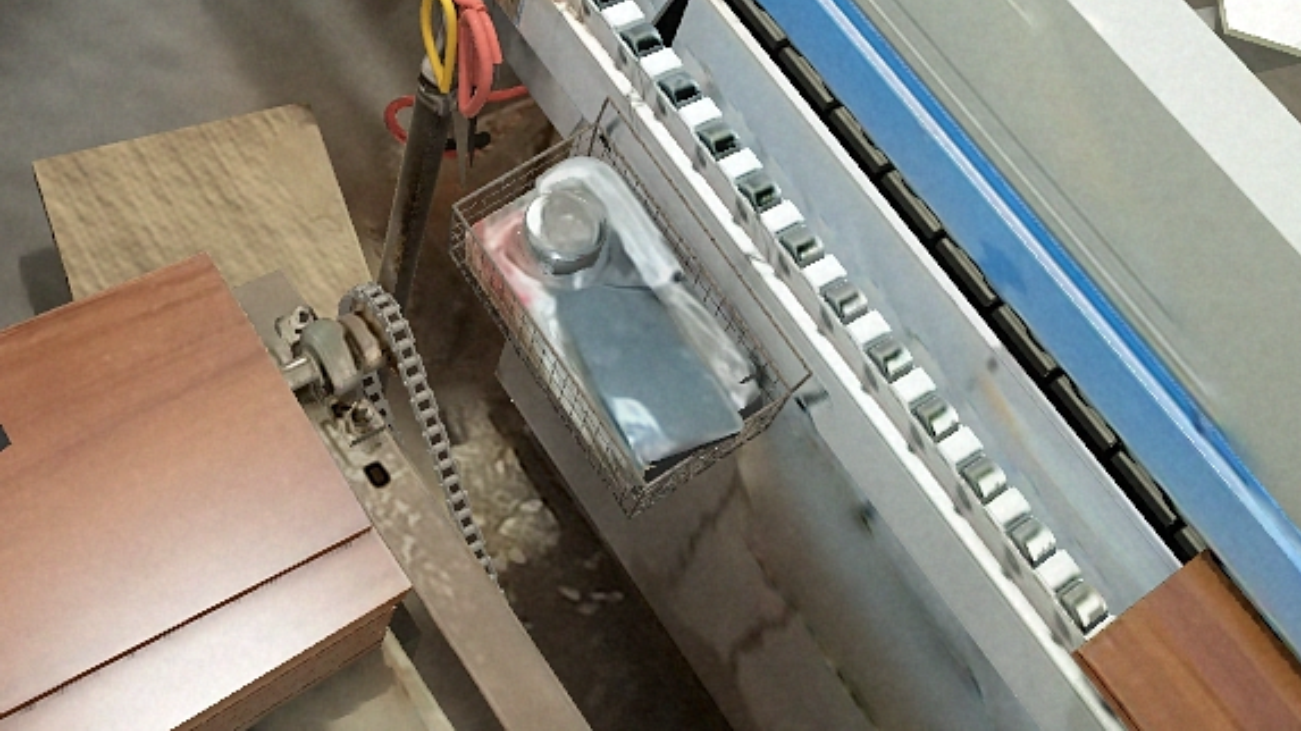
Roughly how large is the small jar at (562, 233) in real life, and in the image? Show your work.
Physical span: about 6.2 cm
Edge pixels: (520, 233), (606, 233)
Apparent span = 606 - 520 = 86 px
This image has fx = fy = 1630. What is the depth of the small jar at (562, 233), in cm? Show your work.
Distance = focal length * physical span / apparent span = 1630 * 6.2 / 86 = 117.5 cm
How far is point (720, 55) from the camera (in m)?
1.273
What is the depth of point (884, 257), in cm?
120.1
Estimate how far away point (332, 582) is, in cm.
101.2
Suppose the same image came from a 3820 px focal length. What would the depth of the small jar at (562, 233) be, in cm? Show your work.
Distance = focal length * physical span / apparent span = 3820 * 6.2 / 86 = 275.4 cm
